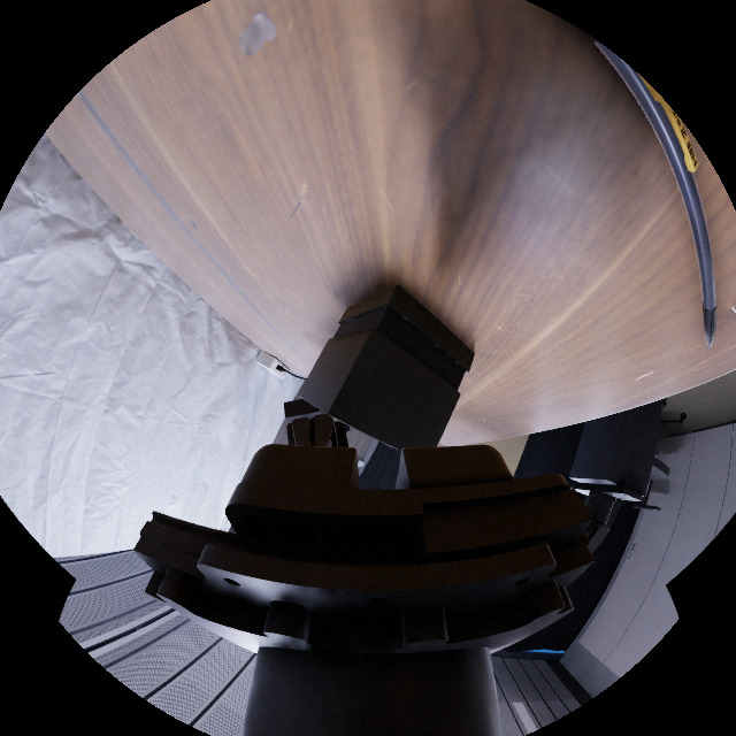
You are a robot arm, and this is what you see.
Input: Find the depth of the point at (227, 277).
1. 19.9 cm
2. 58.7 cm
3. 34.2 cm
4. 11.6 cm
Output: 3
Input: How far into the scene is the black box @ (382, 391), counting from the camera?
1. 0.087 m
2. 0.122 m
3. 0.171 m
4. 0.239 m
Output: 3
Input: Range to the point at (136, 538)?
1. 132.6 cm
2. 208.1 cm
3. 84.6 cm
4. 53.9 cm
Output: 4
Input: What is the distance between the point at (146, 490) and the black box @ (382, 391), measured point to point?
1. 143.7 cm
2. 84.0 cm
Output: 2
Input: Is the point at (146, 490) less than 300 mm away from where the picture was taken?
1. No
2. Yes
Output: 1
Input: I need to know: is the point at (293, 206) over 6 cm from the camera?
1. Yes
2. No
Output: 1
